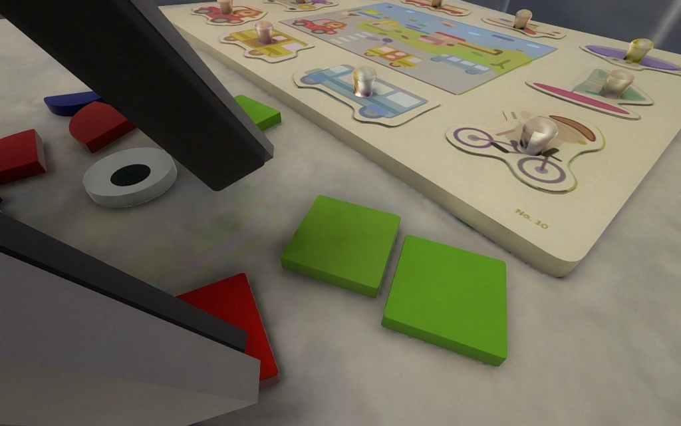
> Tell me: the wooden vehicle puzzle board seen at (499, 62) or pixel (485, 178), which is nearer the camera? Tell me briefly.
Looks like pixel (485, 178).
> Camera-to-green square seen at (468, 305) range? Answer in cm. Roughly is fine. Tell me briefly.
Looks like 7 centimeters.
> By how much does the camera's distance to pixel (225, 82) exceed its distance to pixel (92, 307)? Answer in cm. Roughly is fine. Tell me briefly.
Depth difference is 14 centimeters.
> Camera distance of pixel (336, 324)? Answer in cm. Roughly is fine. Tell me briefly.
Approximately 7 centimeters.
